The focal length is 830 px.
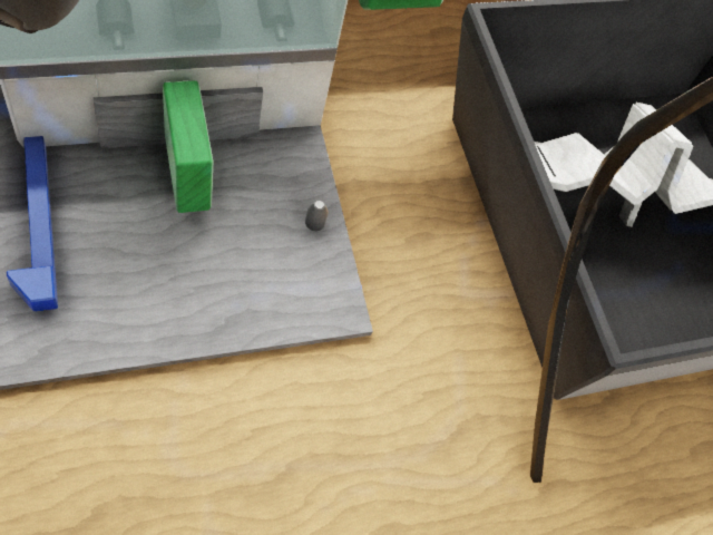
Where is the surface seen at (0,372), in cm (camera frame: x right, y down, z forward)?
(-11.8, 3.5, 27.4)

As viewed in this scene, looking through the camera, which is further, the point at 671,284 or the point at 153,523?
the point at 671,284

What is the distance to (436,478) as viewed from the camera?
28.8 cm

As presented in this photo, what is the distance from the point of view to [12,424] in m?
0.271

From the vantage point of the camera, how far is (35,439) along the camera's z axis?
10.64 inches

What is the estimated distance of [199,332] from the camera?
293 mm

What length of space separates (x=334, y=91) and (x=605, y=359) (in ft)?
0.568

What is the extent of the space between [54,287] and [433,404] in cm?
14.0

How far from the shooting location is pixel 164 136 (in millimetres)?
324

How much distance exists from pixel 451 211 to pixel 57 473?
0.589 ft

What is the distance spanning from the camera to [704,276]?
339 millimetres

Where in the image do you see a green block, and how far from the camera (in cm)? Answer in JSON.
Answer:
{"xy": [216, 112], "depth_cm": 31.8}

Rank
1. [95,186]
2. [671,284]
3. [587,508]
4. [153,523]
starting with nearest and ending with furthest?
[153,523], [587,508], [95,186], [671,284]

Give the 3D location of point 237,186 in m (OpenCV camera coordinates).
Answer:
(-0.047, -0.032, 0.325)

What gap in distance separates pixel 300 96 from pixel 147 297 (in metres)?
0.099

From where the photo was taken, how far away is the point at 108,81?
294mm

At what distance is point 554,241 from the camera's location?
10.78 inches

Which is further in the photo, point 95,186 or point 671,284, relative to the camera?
point 671,284
